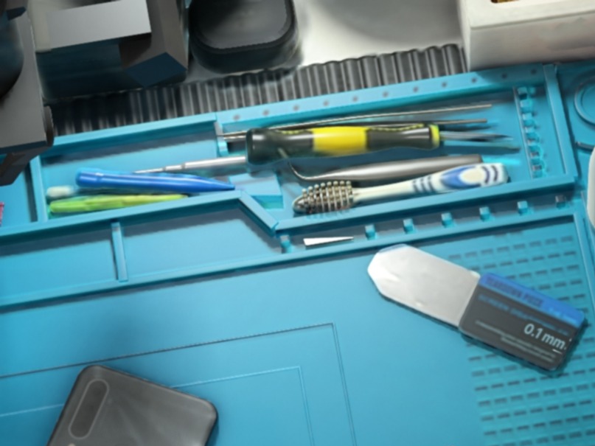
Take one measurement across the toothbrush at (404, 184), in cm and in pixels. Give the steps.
Physical size ≈ 11.2 cm
Endpoints: (292, 202), (507, 168)
Apparent size = √((507 - 292)² + (202 - 168)²) = 218 px
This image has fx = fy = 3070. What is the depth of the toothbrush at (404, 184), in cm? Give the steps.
Distance from the camera = focal length × physical size / apparent size = 3070 × 11.2 / 218 = 157.7 cm
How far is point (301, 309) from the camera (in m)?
1.56
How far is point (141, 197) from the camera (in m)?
1.58
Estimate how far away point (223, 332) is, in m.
1.55
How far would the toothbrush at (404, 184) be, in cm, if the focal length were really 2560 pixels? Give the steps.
Distance from the camera = focal length × physical size / apparent size = 2560 × 11.2 / 218 = 131.5 cm
